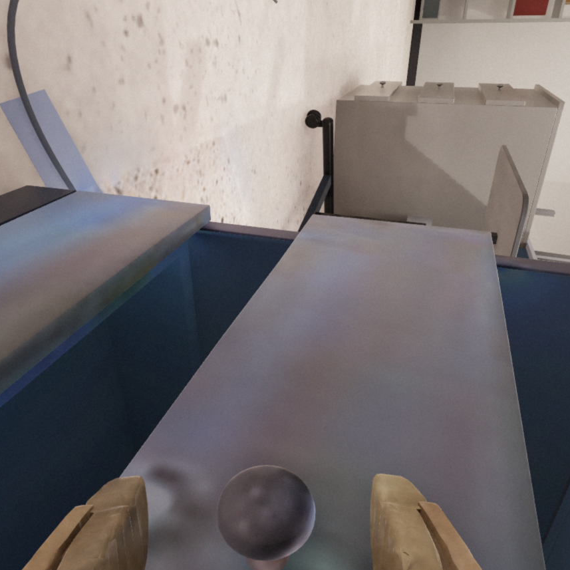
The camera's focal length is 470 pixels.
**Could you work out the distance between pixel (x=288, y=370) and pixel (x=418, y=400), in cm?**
about 6.0cm

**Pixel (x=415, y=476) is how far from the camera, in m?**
about 0.174m

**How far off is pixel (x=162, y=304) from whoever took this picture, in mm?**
about 457mm

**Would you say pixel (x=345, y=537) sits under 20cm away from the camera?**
yep

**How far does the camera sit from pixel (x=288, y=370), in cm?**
about 22.6cm

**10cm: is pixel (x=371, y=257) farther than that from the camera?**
yep

